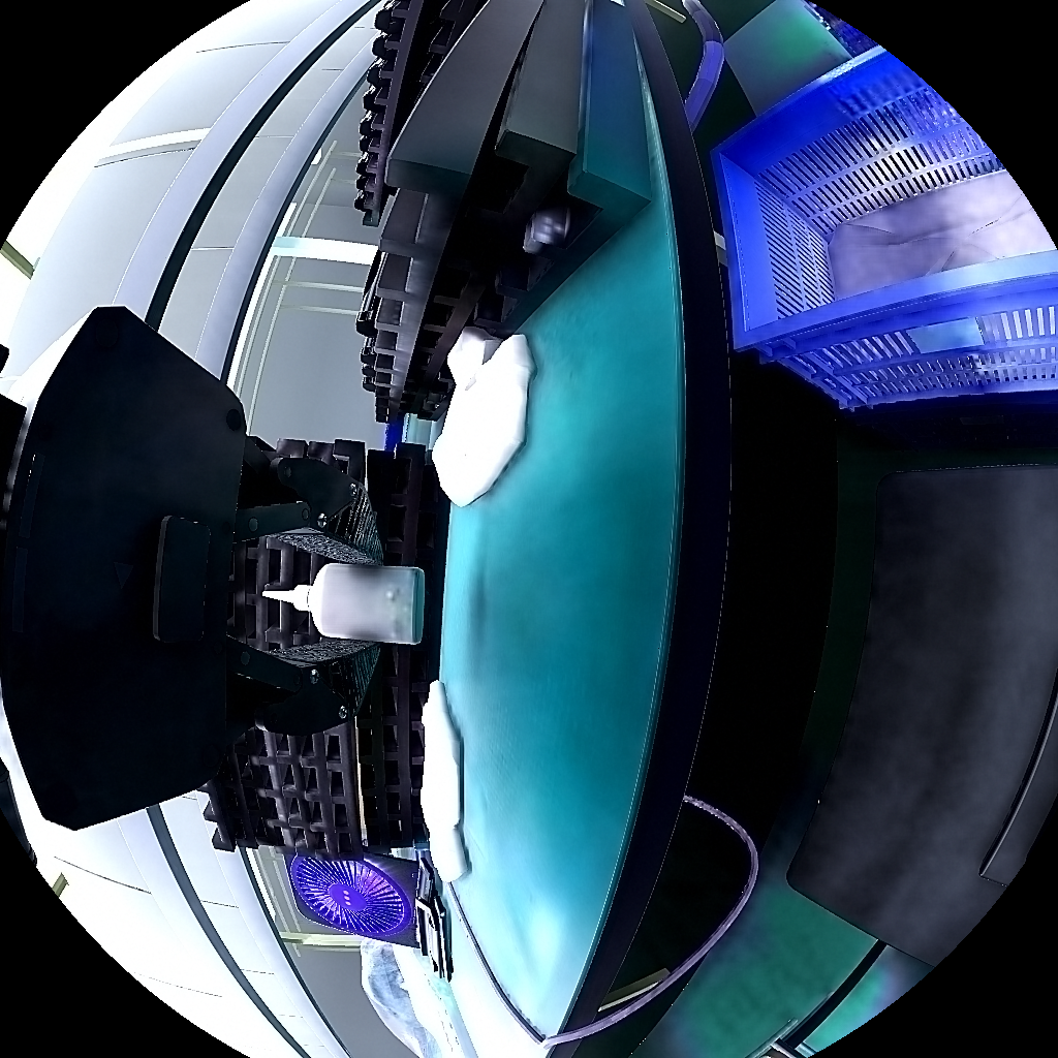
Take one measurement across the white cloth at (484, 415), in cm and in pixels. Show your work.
Physical size ≈ 8.4 cm
Endpoints: (470, 504), (497, 337)
Size in pixels = √((497 − 470)² + (504 − 337)²) = 169 px
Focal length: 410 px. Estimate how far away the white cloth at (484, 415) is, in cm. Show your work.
Depth = focal length × physical size ÷ size in pixels = 410 × 8.4 ÷ 169 = 20.4 cm
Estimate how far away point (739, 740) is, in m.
0.79
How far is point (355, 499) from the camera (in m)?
0.15
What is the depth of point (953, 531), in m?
0.27
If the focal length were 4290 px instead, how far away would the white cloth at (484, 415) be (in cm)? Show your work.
Depth = focal length × physical size ÷ size in pixels = 4290 × 8.4 ÷ 169 = 213.2 cm
